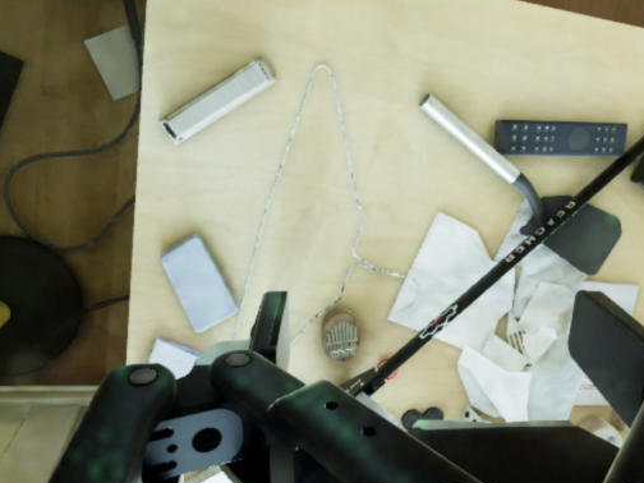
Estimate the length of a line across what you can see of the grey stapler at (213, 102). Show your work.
Actual size: about 13.7 cm
Endpoints: (166, 133), (268, 67)
Size in pixels = sqrt((268 - 166)^2 + (133 - 67)^2) = 121 px
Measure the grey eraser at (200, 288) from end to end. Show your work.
Actual size: about 10.8 cm
Endpoints: (176, 244), (218, 321)
Size in pixels = sqrt((218 - 176)^2 + (321 - 244)^2) = 88 px
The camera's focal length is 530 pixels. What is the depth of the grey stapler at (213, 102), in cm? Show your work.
Distance from the camera = focal length * actual size / size in pixels = 530 * 13.7 / 121 = 60.0 cm
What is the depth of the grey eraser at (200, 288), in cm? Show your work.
Distance from the camera = focal length * actual size / size in pixels = 530 * 10.8 / 88 = 65.0 cm
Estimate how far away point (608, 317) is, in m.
0.141
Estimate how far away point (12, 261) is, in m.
1.254
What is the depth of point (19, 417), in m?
1.255
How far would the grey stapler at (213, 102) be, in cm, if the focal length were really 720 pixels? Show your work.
Distance from the camera = focal length * actual size / size in pixels = 720 * 13.7 / 121 = 81.5 cm
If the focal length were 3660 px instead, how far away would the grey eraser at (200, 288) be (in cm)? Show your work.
Distance from the camera = focal length * actual size / size in pixels = 3660 * 10.8 / 88 = 449.2 cm
